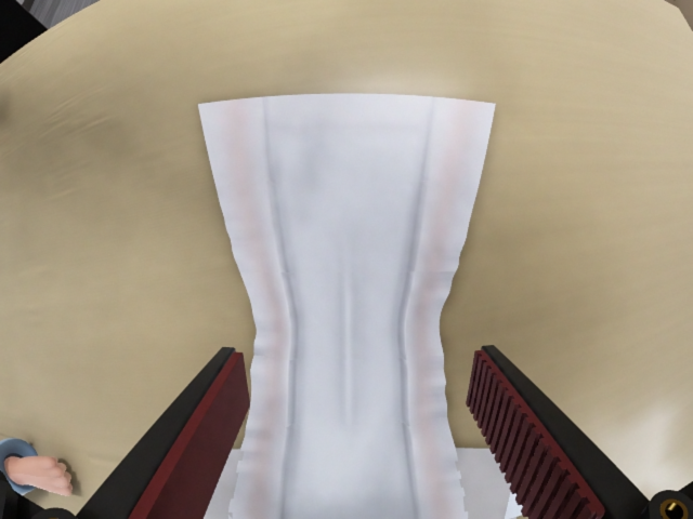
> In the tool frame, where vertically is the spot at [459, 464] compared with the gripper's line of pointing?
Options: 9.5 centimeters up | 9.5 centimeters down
9.5 centimeters down
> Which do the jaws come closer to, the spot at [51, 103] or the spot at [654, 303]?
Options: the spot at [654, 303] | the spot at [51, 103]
the spot at [654, 303]
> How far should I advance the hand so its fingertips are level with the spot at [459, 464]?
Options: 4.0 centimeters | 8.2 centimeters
4.0 centimeters
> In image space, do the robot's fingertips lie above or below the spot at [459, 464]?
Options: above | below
above
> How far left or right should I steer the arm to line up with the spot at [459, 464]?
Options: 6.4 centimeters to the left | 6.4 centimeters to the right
6.4 centimeters to the right
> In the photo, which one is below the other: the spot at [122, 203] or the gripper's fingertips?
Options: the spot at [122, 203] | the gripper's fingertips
the gripper's fingertips
